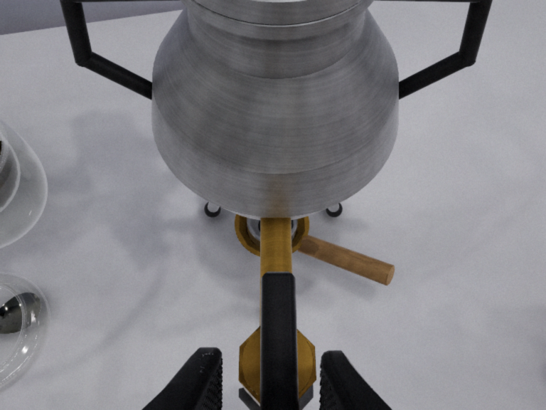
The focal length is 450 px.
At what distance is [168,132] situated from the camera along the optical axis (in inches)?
6.87

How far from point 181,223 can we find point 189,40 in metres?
0.23

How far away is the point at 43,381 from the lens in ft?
1.04

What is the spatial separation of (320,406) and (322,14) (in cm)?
10.0

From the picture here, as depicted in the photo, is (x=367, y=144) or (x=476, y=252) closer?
(x=367, y=144)

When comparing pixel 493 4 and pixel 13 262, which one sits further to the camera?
pixel 493 4

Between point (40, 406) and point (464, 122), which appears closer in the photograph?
point (40, 406)

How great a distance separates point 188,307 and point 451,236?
0.21m

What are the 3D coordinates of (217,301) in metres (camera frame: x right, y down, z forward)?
(-0.042, 0.073, 0.343)

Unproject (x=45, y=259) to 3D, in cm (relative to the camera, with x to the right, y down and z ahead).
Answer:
(-17.9, 4.3, 35.7)

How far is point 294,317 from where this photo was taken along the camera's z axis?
0.412 ft

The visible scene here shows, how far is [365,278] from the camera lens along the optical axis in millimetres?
351

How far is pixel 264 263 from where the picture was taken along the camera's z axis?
17.8 cm

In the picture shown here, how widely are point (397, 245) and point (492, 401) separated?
0.414 ft

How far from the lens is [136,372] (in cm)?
32.0

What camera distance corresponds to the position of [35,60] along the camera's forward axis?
1.471 feet

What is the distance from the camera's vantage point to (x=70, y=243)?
36.3 centimetres
